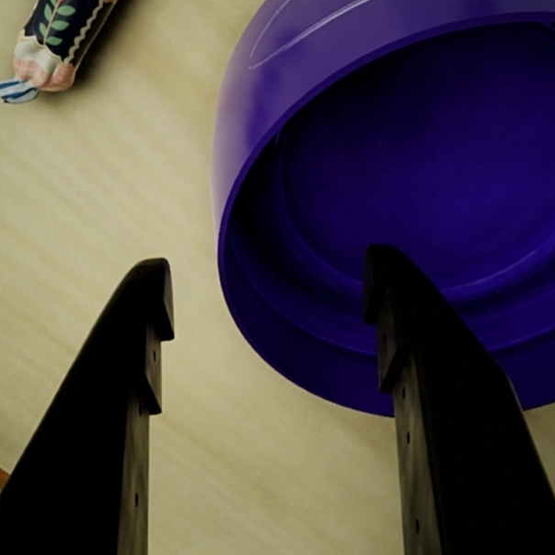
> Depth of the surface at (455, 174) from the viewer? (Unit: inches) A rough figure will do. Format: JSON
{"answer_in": 4}
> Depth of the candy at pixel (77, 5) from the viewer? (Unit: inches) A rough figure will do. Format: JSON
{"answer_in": 4}
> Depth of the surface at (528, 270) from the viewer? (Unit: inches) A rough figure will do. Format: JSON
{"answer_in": 5}
